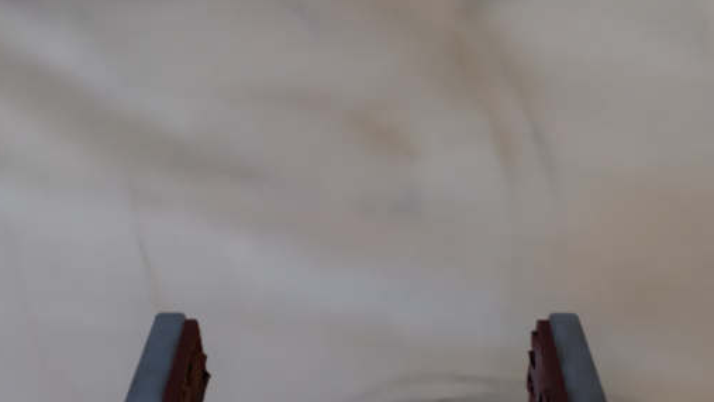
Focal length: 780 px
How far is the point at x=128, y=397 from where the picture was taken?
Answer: approximately 128 mm
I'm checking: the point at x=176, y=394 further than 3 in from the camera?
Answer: yes
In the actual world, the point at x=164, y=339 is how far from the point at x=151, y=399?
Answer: approximately 13 mm
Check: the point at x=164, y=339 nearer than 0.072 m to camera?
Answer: no
